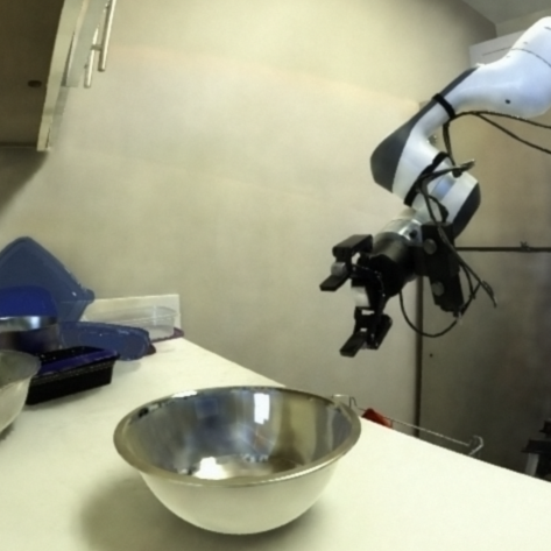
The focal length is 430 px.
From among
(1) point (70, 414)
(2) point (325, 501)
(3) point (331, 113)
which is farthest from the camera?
(3) point (331, 113)

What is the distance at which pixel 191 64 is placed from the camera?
3.515 ft

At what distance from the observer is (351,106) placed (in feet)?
4.513

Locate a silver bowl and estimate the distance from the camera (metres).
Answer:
(259,472), 0.389 metres

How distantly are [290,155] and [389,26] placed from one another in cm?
77.0

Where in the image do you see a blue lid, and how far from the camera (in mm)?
[128, 351], 811 mm

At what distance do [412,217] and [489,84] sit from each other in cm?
23.9

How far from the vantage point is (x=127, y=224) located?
1015mm

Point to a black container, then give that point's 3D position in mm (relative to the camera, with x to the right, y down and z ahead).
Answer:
(91, 378), at (-300, 162, 643)

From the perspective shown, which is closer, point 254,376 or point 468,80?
point 468,80

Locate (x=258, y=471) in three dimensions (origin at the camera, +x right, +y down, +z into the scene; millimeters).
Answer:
(-21, 189, 390)

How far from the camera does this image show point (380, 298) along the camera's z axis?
55.0 cm

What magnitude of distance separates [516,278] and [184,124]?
109.5 centimetres

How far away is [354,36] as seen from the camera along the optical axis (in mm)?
1373

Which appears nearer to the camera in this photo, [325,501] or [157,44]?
[325,501]

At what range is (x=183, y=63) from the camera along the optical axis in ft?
3.473

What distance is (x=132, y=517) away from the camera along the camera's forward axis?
31.0cm

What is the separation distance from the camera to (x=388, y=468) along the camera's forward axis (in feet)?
1.260

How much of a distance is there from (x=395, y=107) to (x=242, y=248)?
82.9 cm

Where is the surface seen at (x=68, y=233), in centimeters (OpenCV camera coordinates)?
(-49.2, -9.7, 93.8)
